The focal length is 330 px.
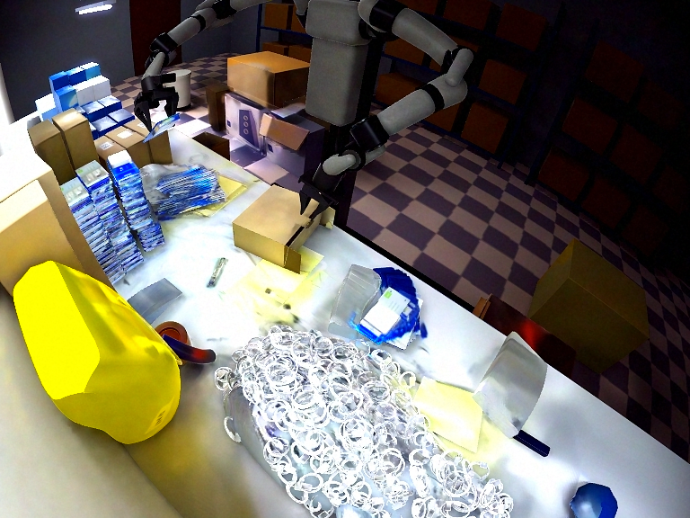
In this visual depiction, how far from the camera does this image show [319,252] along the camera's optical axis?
3.057ft

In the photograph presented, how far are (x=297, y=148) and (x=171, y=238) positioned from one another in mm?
1488

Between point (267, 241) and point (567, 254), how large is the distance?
1.766 meters

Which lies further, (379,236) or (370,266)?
(379,236)

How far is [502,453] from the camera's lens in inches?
23.24

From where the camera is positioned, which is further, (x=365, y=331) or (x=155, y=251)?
(x=155, y=251)

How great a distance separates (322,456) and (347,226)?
173.6 cm

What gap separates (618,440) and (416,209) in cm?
198.7

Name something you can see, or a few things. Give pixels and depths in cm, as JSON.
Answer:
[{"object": "yellow container", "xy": [116, 360], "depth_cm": 30.6}, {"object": "white card", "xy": [395, 304], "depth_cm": 80.1}, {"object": "carton", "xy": [592, 305], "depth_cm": 140.6}, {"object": "pale yellow paper", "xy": [464, 429], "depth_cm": 62.3}]

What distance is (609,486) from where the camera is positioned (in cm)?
51.2

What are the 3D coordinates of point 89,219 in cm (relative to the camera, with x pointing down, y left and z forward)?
(-9.1, 59.4, 59.8)

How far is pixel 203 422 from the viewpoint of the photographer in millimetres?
561

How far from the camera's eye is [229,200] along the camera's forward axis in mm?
1030

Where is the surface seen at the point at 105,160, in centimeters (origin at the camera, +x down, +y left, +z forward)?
(-32.0, 77.9, 83.7)

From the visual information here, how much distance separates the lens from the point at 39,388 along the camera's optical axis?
0.287 m

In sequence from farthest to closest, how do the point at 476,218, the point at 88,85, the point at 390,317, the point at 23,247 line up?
the point at 476,218
the point at 88,85
the point at 390,317
the point at 23,247

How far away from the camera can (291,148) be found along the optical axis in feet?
7.497

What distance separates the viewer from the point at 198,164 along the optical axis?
115.8 cm
